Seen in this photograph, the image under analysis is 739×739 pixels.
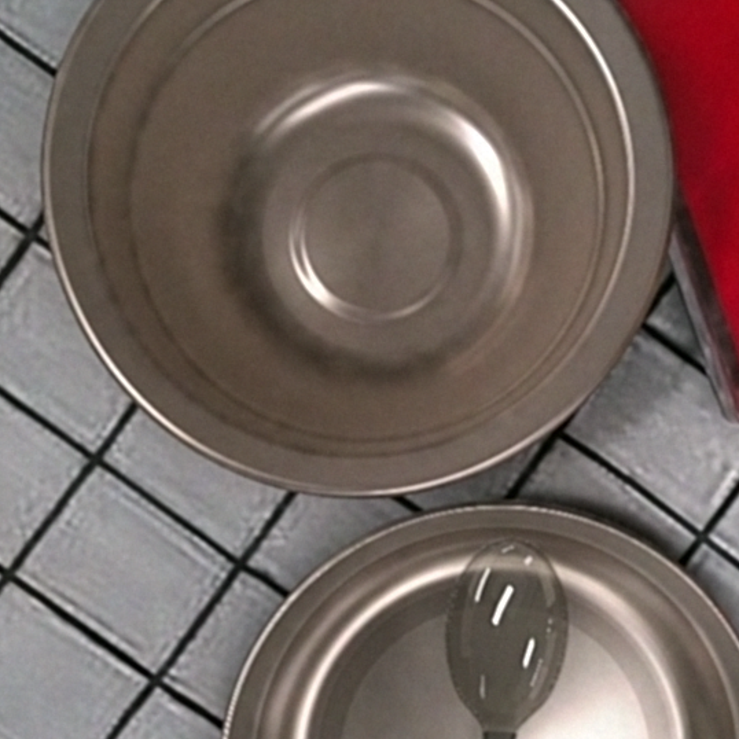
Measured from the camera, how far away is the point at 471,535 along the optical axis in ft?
0.711

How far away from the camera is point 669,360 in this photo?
8.64 inches

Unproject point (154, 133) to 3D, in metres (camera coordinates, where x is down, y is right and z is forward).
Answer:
(-0.054, -0.049, 0.211)

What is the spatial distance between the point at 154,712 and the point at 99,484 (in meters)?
0.062

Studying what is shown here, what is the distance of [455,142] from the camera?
0.751 feet

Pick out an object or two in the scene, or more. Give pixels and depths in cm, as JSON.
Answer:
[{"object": "empty silver bowl", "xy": [334, 129], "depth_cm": 23.3}, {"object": "spoon", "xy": [506, 644], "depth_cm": 21.5}]

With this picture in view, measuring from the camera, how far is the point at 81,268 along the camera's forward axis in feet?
0.630

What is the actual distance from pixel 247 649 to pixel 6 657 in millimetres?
63

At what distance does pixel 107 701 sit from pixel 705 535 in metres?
0.164

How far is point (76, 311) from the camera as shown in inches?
7.53

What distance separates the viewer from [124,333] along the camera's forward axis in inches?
7.50

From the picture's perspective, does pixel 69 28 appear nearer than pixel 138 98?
No

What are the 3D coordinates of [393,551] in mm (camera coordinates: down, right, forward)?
(47, 7, 217)

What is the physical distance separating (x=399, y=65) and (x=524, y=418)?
10.2 cm

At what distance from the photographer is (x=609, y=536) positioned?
0.207 m

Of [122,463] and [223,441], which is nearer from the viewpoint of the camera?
[223,441]

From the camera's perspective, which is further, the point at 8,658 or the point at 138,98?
the point at 8,658

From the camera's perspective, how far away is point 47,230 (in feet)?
0.635
